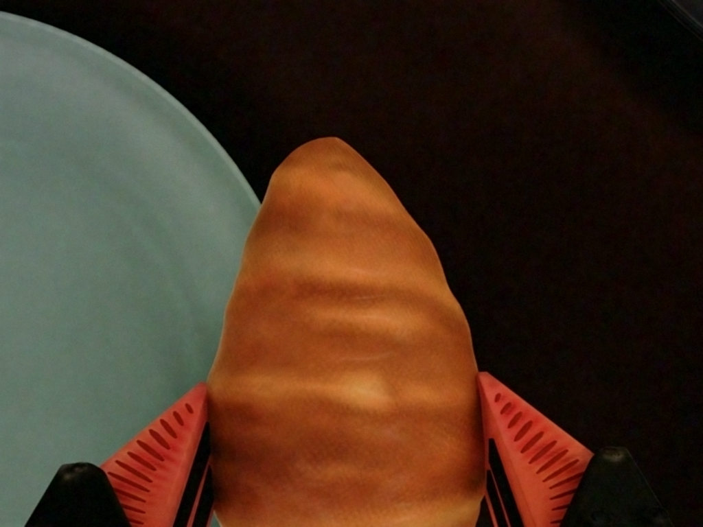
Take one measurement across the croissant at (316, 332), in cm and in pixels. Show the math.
True size ≈ 5.9 cm
Edges: (221, 332), (470, 332)
Apparent size = 470 - 221 = 249 px
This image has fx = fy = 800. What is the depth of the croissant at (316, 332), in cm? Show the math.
Distance from the camera = focal length × true size / apparent size = 800 × 5.9 / 249 = 19.0 cm
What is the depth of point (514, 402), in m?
0.178
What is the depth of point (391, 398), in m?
0.170
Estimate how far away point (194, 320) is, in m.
0.269
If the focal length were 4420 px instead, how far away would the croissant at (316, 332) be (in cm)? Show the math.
Distance from the camera = focal length × true size / apparent size = 4420 × 5.9 / 249 = 104.7 cm
